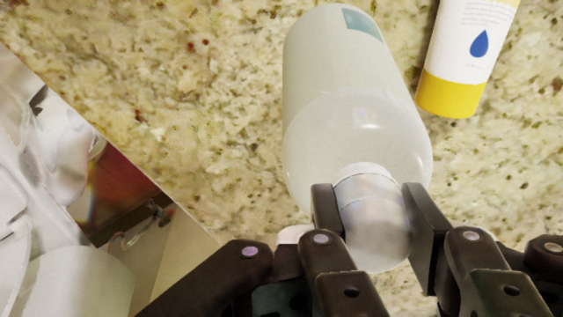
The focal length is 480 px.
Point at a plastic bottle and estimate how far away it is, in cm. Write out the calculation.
Pixel: (343, 58)
Edges: (282, 119), (407, 88)
Span in pixels = √((407 - 282)² + (119 - 88)²) = 129 px
Real span ≈ 5.2 cm
Depth = focal length × real span / span in pixels = 480 × 5.2 / 129 = 19.3 cm
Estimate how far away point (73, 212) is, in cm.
153.1
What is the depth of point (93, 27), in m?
0.332
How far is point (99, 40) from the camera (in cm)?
33.7
